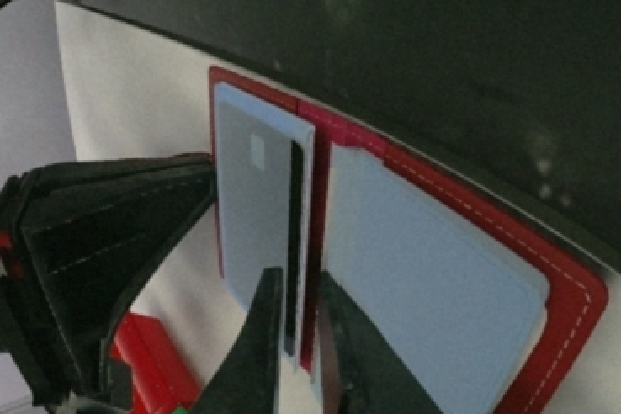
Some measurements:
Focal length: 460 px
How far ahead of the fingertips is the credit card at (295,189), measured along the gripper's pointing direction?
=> 11 mm
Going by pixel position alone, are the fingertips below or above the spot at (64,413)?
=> above
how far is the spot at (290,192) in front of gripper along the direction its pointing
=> 14 mm
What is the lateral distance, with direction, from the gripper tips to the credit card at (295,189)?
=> 2 mm to the left
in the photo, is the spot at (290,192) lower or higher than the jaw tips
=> higher
